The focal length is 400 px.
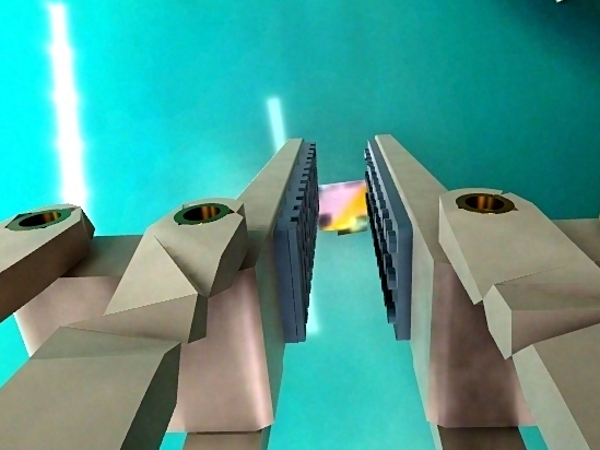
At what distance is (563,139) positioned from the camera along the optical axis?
123 mm

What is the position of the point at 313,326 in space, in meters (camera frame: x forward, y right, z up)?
(0.132, 0.005, -0.032)

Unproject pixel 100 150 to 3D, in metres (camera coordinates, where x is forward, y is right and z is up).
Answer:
(0.144, -0.069, 0.027)

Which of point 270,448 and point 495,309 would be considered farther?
point 270,448

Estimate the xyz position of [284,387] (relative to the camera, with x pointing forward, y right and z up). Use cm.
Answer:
(13.2, -0.4, -5.0)

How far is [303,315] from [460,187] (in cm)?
8.9

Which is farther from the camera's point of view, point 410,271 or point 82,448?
point 410,271

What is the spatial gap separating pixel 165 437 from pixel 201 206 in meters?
0.116

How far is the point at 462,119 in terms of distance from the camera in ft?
0.420

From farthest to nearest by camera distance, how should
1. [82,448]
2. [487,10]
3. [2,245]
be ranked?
[487,10] → [2,245] → [82,448]

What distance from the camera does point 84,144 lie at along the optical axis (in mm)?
145

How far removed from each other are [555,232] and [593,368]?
0.017 m

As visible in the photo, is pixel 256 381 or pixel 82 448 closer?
pixel 82 448

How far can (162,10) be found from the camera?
0.473 feet

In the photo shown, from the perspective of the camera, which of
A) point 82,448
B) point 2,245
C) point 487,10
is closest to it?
point 82,448

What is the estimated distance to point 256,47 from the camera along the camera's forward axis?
0.455 feet

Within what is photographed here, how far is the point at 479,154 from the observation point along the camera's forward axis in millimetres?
127

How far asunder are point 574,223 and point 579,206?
0.096m

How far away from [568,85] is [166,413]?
0.497 ft

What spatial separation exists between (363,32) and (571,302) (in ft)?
0.428

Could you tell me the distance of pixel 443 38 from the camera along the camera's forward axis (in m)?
0.130

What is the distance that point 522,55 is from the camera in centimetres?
12.6

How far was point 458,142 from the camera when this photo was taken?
0.420ft
